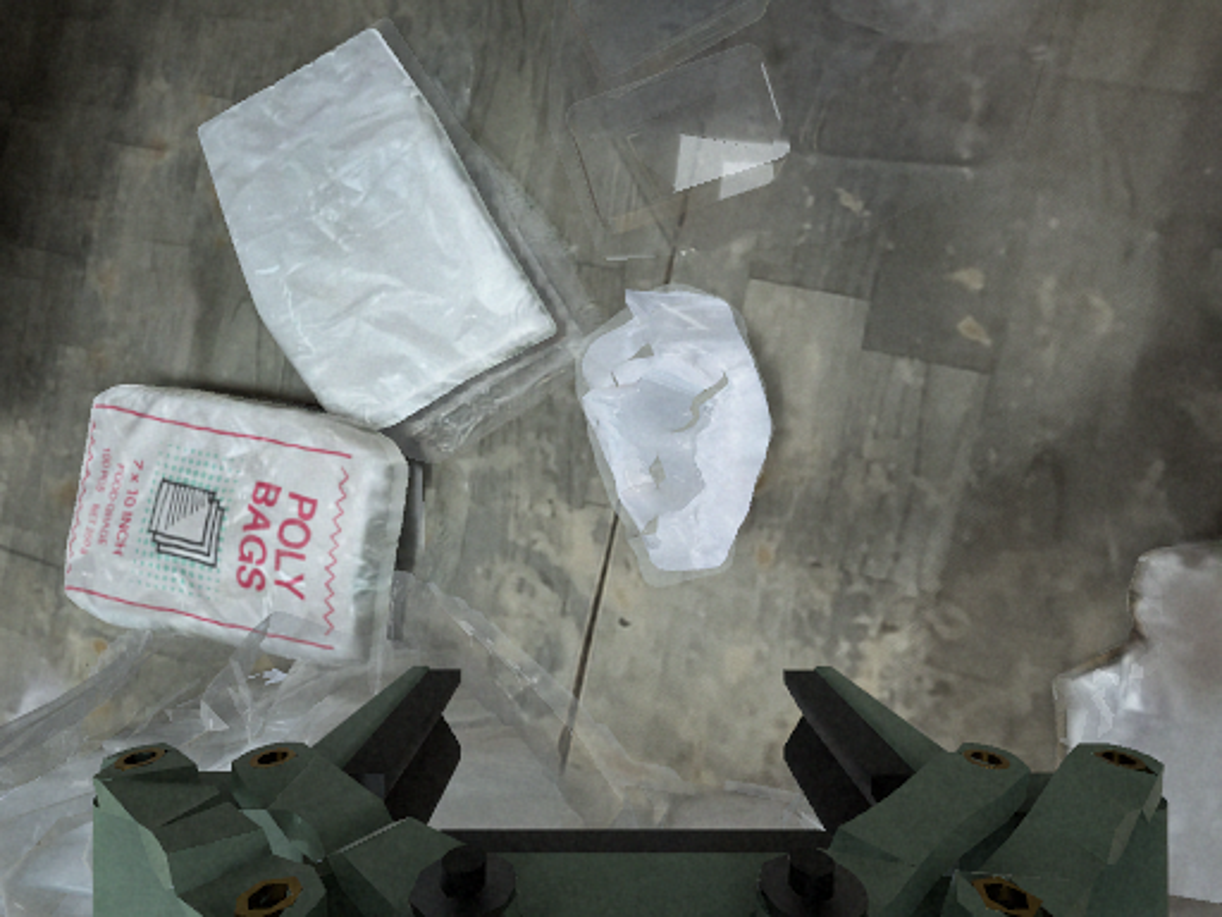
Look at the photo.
length of the crumpled white sheet at (698, 428)	15.0 cm
farthest of the crumpled white sheet at (698, 428) and the clear plastic rectangle at (698, 134)	the clear plastic rectangle
true length of the clear plastic rectangle at (698, 134)	12.3 cm
the crumpled white sheet at (698, 428) width across	10.3 cm
